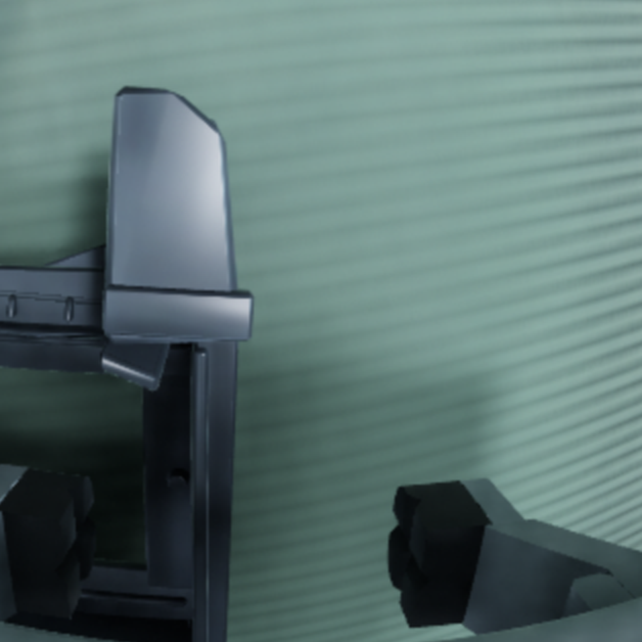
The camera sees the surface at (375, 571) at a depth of 17.2 cm.
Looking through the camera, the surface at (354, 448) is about 15.8 cm away.
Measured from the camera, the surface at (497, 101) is 14.1 cm away.
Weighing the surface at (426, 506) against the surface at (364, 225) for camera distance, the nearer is the surface at (426, 506).
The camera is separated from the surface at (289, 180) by 13.4 cm.
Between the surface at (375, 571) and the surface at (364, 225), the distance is 10.5 cm.
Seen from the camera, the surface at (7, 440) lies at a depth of 13.6 cm.
